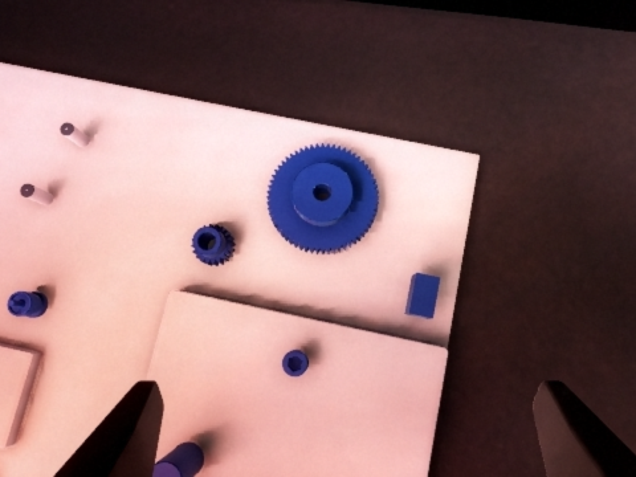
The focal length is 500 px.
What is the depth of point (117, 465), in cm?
9.3
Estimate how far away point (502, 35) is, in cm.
31.0
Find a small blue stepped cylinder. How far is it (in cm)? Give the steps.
Pixel: (33, 301)
Edge pixels: (6, 304), (47, 304)
Apparent span = 47 - 6 = 41 px
Physical span ≈ 2.1 cm
Depth = focal length · physical span / apparent span = 500 · 2.1 / 41 = 25.6 cm
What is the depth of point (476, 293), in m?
0.283
